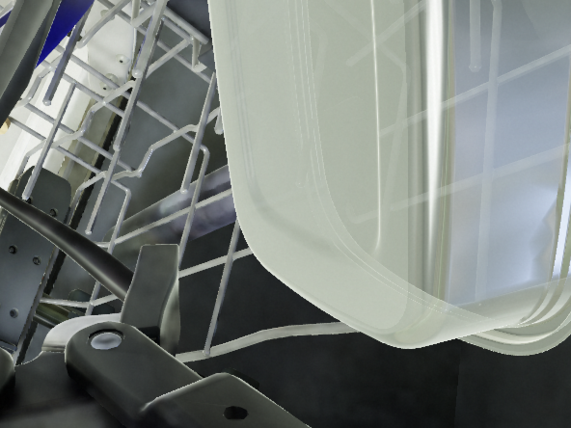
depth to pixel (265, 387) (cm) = 73
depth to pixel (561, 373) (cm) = 87
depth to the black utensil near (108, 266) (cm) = 47
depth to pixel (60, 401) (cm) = 10
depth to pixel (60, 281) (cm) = 61
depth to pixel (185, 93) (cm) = 76
